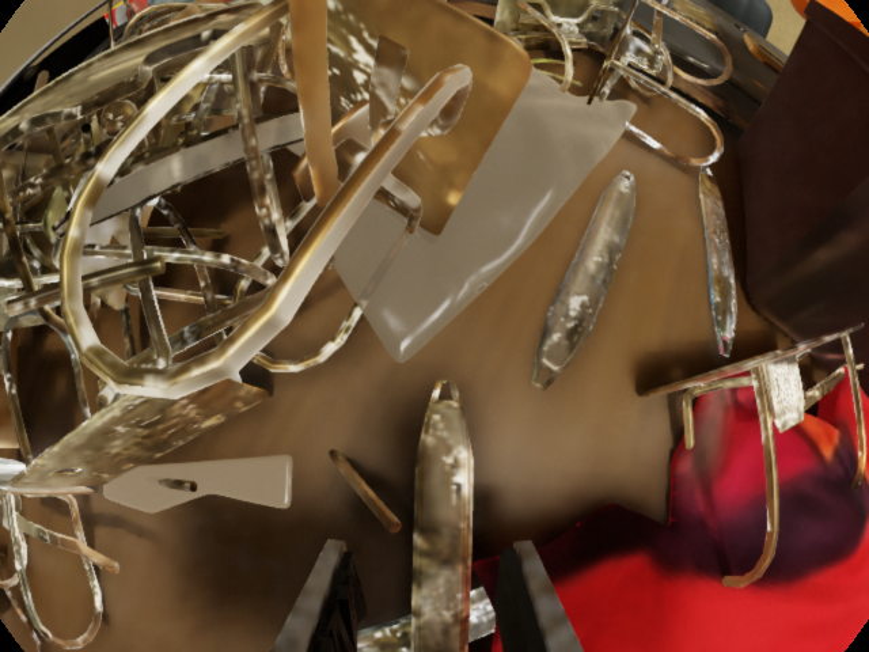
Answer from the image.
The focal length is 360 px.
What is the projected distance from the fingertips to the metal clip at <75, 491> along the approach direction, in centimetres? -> Around 1.7 cm
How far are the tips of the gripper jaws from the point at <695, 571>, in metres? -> Around 0.091 m
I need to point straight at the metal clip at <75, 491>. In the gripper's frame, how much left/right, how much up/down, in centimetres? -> Left: 14.8 cm, down: 1.4 cm
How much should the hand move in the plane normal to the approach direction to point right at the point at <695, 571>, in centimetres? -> Right: 8.7 cm, down: 2.5 cm
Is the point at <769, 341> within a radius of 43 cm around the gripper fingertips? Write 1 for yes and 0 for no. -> 1
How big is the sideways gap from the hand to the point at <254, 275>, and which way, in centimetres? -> Left: 5.2 cm
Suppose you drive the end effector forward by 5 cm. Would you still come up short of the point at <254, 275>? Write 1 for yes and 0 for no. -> 0
